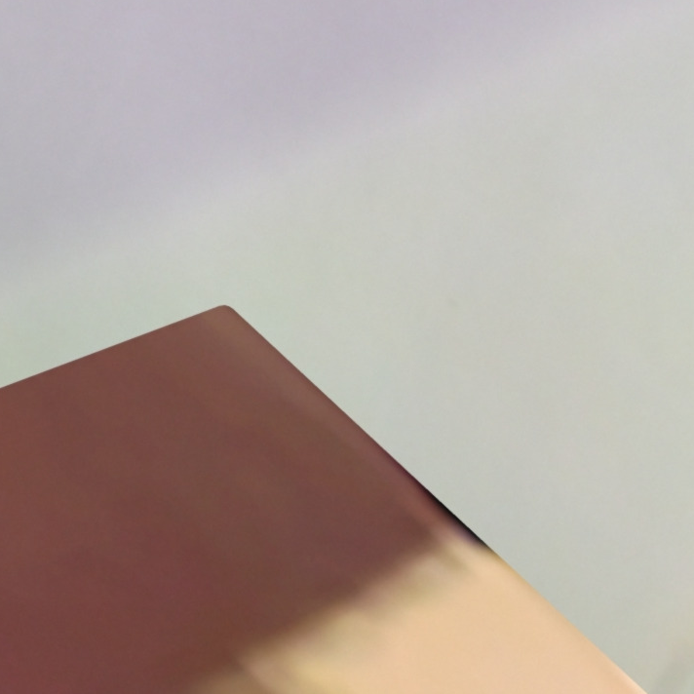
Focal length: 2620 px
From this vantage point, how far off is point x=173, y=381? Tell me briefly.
Approximately 42.3 centimetres.
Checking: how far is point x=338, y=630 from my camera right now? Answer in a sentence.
The depth is 39.3 centimetres.
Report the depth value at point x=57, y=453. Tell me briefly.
Depth: 39.8 centimetres.
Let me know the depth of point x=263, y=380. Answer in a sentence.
Point x=263, y=380 sits about 43.3 centimetres away.
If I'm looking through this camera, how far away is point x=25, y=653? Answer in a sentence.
It's about 36.3 centimetres away.
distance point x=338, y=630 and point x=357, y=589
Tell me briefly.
Best guess: 1.1 centimetres.
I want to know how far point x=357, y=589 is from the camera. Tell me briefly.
40.2 centimetres from the camera.
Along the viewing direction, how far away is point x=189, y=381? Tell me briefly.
42.4 centimetres.
